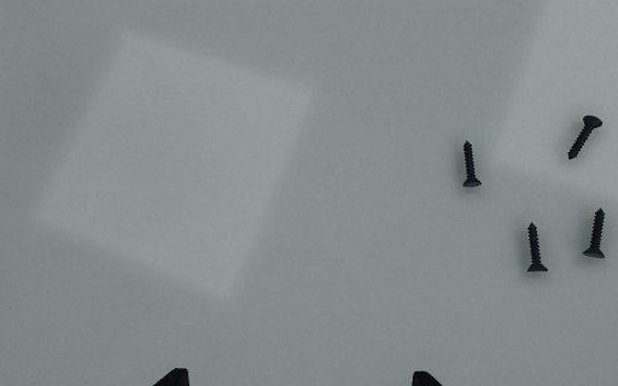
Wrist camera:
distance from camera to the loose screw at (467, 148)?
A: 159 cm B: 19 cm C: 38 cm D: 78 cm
B
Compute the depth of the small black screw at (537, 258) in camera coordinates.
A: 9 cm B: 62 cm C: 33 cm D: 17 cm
D
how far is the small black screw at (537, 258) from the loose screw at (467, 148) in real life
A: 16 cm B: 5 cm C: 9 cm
B
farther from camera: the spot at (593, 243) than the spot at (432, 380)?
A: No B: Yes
B
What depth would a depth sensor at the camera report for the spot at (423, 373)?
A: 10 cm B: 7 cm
A
